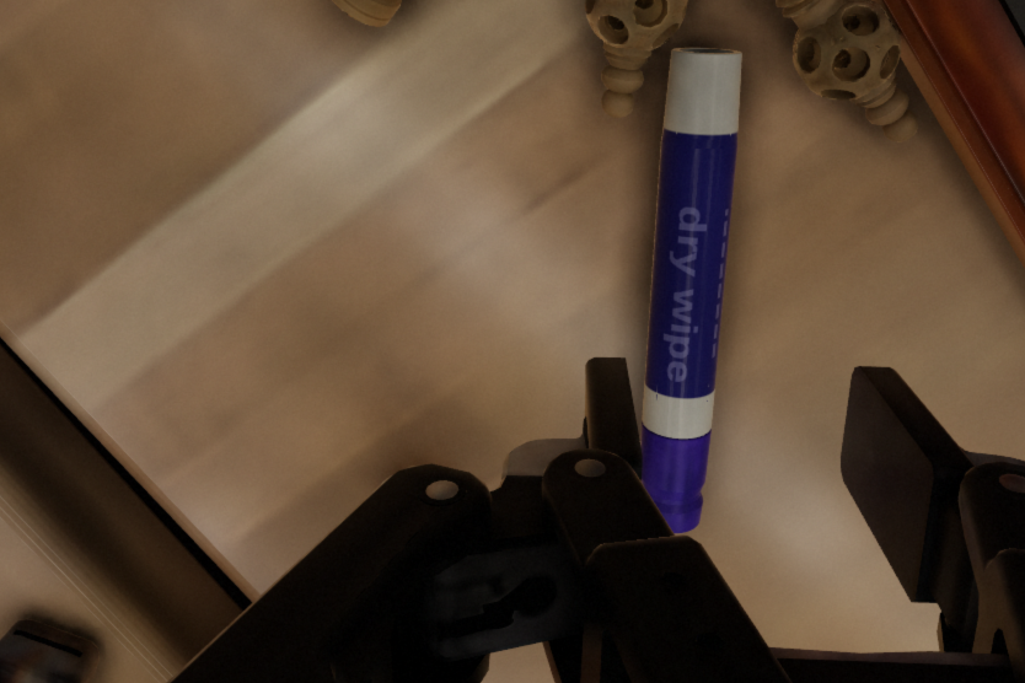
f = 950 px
**I'm about to grab the blue marker @ (685, 183). How wide is it?**
17 millimetres.

**Figure out the length of the blue marker @ (685, 183).**
91 millimetres.

**The blue marker @ (685, 183) is how far from the camera?**
210 millimetres.

